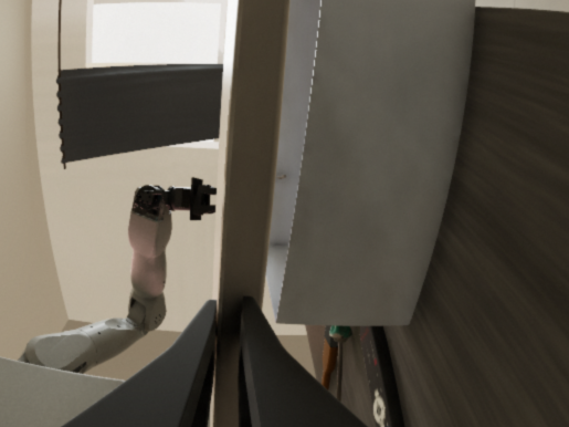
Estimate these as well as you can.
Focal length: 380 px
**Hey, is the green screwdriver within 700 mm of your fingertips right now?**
yes

